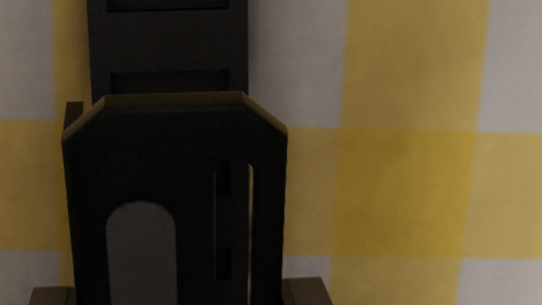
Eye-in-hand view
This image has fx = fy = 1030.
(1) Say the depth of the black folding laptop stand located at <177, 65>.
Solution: 186 millimeters
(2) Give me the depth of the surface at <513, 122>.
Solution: 206 millimeters
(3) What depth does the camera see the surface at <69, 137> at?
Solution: 127 millimeters
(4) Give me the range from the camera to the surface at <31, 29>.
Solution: 190 millimeters
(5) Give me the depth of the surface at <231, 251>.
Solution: 200 millimeters
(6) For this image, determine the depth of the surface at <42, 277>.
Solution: 205 millimeters
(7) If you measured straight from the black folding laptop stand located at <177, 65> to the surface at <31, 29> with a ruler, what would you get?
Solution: 29 millimeters
